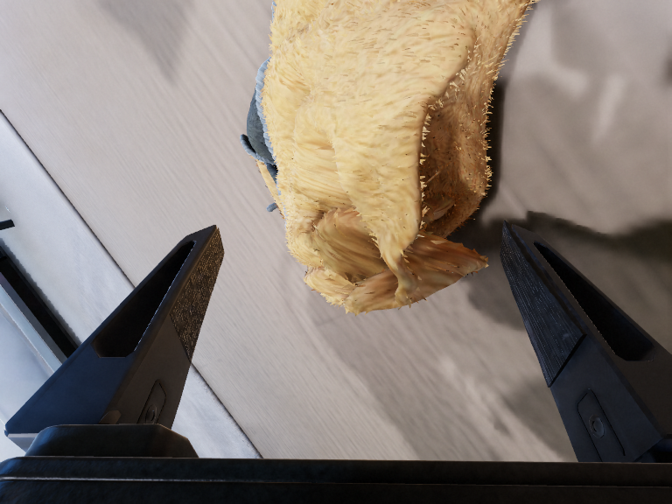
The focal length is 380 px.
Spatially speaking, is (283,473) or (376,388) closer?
(283,473)

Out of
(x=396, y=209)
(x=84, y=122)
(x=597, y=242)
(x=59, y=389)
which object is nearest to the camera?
(x=59, y=389)

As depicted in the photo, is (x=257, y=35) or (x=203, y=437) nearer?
(x=257, y=35)

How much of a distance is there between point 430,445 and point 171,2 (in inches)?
12.42

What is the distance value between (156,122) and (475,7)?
258 millimetres

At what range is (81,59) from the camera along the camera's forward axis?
0.312 metres

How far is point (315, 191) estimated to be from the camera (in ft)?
0.476

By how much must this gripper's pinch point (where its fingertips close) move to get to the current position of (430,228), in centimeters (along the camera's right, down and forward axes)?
(2.8, -0.4, 3.2)

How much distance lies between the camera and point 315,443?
412 millimetres

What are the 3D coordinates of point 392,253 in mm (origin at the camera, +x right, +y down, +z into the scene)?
(17, 0, 111)

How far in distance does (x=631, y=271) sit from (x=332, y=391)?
24.4 cm

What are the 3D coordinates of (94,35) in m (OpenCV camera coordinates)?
(-0.177, -0.159, 0.278)

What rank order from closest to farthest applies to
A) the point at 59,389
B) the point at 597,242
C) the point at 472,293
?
the point at 59,389 → the point at 597,242 → the point at 472,293

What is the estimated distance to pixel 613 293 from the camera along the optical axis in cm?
13.3

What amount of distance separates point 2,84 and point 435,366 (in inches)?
25.31

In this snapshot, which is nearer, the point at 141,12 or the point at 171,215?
the point at 141,12

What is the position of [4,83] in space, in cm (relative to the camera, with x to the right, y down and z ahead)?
(-43.0, -21.9, 49.2)

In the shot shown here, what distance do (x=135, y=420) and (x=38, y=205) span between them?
2.824 feet

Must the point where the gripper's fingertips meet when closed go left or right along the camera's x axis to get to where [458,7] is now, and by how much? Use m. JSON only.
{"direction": "right", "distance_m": 0.020}

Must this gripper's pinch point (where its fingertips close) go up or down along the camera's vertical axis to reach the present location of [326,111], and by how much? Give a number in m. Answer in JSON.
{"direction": "up", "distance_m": 0.037}

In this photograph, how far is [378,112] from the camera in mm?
99

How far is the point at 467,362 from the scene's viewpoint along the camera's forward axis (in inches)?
7.77

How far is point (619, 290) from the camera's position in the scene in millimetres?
131

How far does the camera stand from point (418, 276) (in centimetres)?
12.1

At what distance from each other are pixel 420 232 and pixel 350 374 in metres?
0.187

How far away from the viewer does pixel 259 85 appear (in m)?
0.169

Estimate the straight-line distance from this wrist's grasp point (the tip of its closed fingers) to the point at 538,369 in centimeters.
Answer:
11.2
